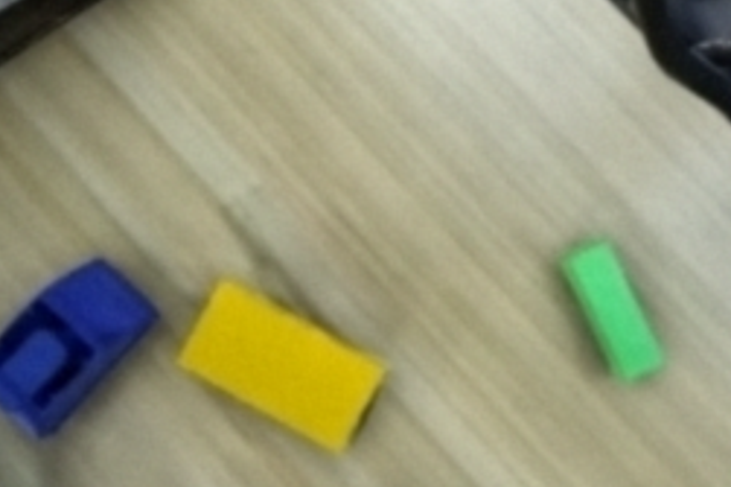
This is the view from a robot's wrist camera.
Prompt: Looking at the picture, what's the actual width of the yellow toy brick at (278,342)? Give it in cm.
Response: It's about 3.3 cm across.

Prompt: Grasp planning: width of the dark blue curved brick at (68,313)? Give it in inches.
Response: Around 1.4 in, I'd say.

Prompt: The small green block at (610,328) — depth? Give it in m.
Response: It's about 0.213 m away.

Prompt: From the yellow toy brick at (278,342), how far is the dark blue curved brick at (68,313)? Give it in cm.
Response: 7.5 cm or so.

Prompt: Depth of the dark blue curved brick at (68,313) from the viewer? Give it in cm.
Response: The camera is 21.0 cm from the dark blue curved brick at (68,313).

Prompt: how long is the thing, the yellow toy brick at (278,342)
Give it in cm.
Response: Roughly 6.3 cm.

